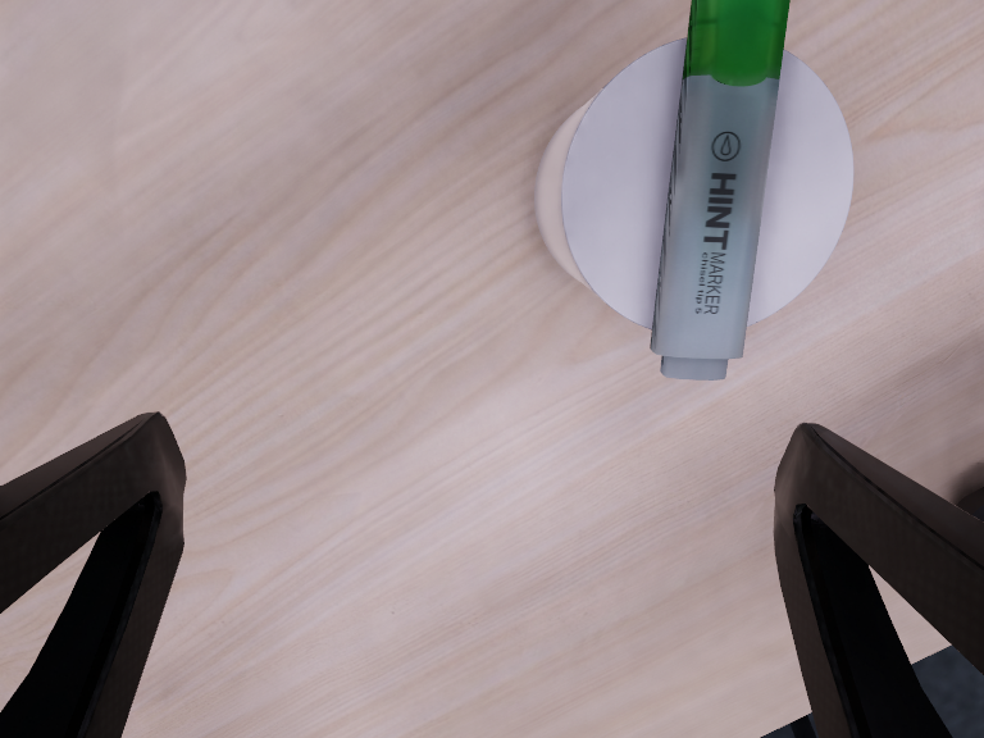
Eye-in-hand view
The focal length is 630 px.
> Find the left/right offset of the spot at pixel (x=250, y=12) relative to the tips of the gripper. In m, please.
left: 0.096 m
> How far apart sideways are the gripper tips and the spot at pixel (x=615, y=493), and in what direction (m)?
right: 0.062 m
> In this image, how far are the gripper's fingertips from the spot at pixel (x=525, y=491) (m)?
0.215 m
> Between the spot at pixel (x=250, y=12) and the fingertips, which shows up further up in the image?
the spot at pixel (x=250, y=12)
